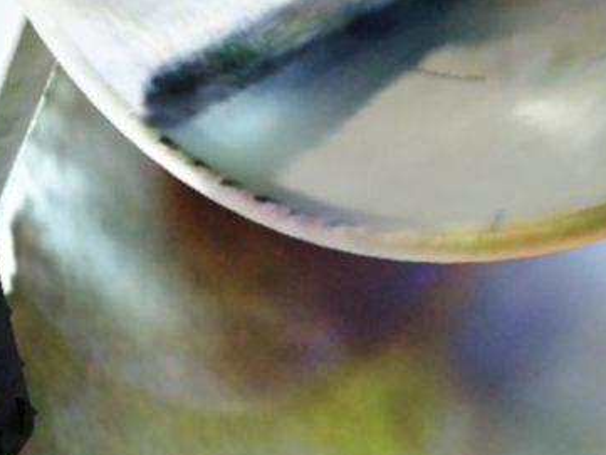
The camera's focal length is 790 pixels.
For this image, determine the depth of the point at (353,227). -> Roughly 11.8 cm.
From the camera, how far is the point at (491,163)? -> It's about 13.1 cm away.
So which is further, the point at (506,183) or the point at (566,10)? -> Looks like the point at (566,10).
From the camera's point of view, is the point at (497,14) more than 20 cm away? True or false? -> False.
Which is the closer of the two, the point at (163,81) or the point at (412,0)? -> The point at (163,81) is nearer.
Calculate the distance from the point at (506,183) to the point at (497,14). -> Just about 4.9 cm.
